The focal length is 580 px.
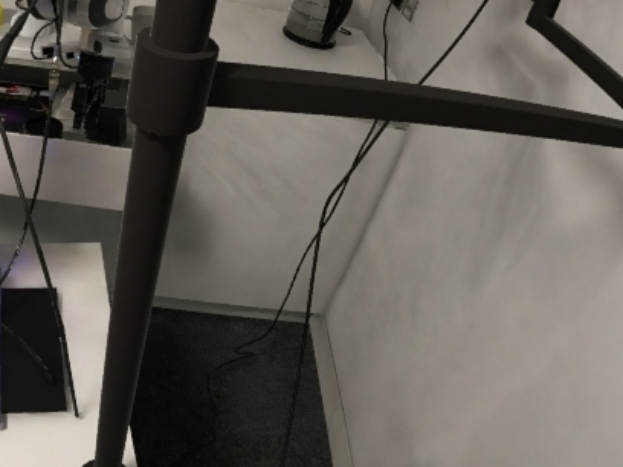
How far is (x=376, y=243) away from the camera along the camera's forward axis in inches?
64.17

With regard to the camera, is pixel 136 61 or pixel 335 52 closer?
pixel 136 61

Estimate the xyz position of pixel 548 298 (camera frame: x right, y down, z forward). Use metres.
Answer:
(0.403, 0.111, 0.928)

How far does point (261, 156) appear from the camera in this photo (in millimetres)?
1490

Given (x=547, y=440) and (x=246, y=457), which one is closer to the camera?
(x=547, y=440)

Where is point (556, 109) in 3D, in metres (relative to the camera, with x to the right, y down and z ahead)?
(0.218, -0.105, 0.474)

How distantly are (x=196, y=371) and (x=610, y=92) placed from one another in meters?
1.48

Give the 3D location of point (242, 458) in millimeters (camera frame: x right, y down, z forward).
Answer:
(-182, 645, 1572)

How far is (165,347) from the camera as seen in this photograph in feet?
5.84

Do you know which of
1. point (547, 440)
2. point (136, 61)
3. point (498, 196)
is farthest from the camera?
point (498, 196)

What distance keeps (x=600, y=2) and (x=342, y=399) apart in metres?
1.27

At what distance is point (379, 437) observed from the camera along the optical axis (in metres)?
1.43

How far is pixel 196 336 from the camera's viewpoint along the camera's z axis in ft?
6.08

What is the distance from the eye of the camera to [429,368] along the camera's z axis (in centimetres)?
126.0

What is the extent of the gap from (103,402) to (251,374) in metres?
1.32

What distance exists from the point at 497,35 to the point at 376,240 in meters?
0.69

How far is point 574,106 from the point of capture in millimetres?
906

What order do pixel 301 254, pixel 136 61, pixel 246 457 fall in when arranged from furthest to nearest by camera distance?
pixel 301 254 → pixel 246 457 → pixel 136 61

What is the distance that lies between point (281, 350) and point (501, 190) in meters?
1.06

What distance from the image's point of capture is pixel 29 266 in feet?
2.96

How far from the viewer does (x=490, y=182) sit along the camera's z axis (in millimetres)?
1134

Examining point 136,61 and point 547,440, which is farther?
point 547,440

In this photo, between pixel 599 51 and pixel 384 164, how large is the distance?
783 mm
